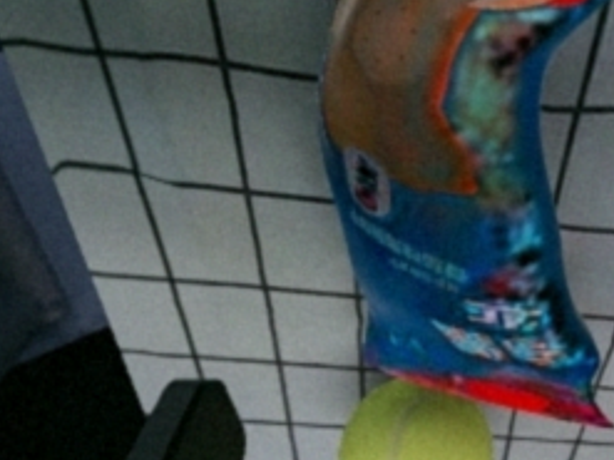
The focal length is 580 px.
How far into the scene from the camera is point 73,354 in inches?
24.94

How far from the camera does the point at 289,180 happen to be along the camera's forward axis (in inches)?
8.83

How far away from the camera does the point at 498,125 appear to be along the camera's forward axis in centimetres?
14.0

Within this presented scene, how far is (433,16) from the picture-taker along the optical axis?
12.7 centimetres

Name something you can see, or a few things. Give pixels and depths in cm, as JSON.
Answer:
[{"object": "yellow tennis ball", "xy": [433, 448], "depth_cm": 22.7}]

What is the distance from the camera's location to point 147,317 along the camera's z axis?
0.953 ft

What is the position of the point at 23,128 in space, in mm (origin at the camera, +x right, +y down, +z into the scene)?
(-172, -69, 467)

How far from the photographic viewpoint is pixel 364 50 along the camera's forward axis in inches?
5.42

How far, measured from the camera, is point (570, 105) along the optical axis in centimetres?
17.5

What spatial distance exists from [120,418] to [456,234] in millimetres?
482

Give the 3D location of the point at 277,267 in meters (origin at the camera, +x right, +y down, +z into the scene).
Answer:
(-0.007, 0.015, 0.254)

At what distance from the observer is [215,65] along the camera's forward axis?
0.667 feet
